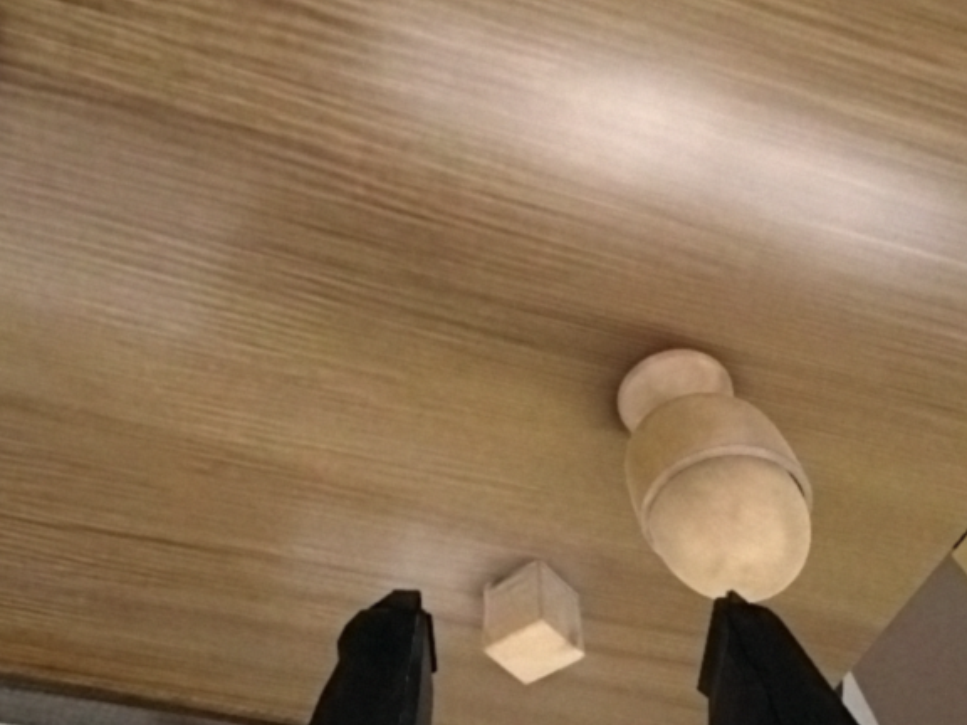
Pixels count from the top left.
1. which direction should the robot hand go, and how much, to face the wooden egg cup @ (685, 425) straight on
Answer in cm. No need to be exact. Use a full sentence.
To line the gripper up with the wooden egg cup @ (685, 425), it should move 4 cm to the right and 0 cm up.
2. how much do we shift the wrist sideways to center the fingers on the wooden ball @ (763, 519)
Answer in cm. No need to be exact. Use a full sentence.
The left/right gap between the gripper fingers and the wooden ball @ (763, 519) measures 5 cm to the right.
3. After going 5 cm forward, am I still short of the wooden ball @ (763, 519)? Return a boolean.
false
4. Say the move that gets the fingers lined up with the surface at (865, 116). Answer in cm. No need to be exact. Use a full sentence.
The end effector points straight at the surface at (865, 116) after shifting 9 cm to the right and 8 cm up.
5. Which way is the surface at (62, 524) from the gripper, left or right? Use a full sentence.
Horizontally, the surface at (62, 524) is offset from the gripper to the left.
6. The wooden cube — how far ahead of the fingertips along the approach axis? Answer in cm. No need to be exact. Use a full sentence.
The wooden cube lies ahead of the gripper tips, along the gripper axis, by 8 cm.
